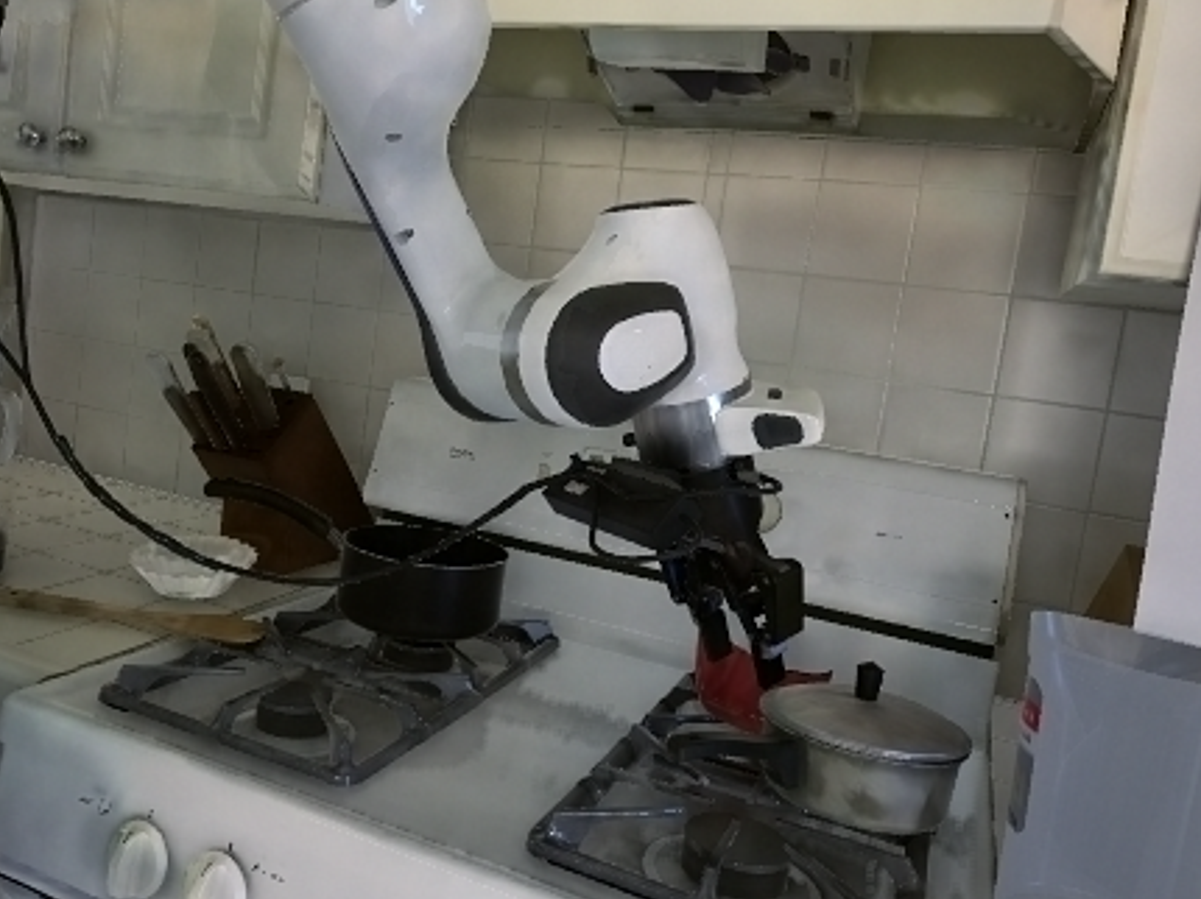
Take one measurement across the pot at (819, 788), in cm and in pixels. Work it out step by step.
Real size: about 22.4 cm
Edges: (667, 740), (951, 797)
Apparent size = sqrt((951 - 667)^2 + (797 - 740)^2) = 290 px
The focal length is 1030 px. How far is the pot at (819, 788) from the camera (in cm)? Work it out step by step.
Depth = focal length * real size / apparent size = 1030 * 22.4 / 290 = 79.6 cm
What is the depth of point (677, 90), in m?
1.217
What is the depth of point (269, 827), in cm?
73.8
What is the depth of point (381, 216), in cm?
65.8
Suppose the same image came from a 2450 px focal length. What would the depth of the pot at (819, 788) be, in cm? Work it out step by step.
Depth = focal length * real size / apparent size = 2450 * 22.4 / 290 = 189.2 cm
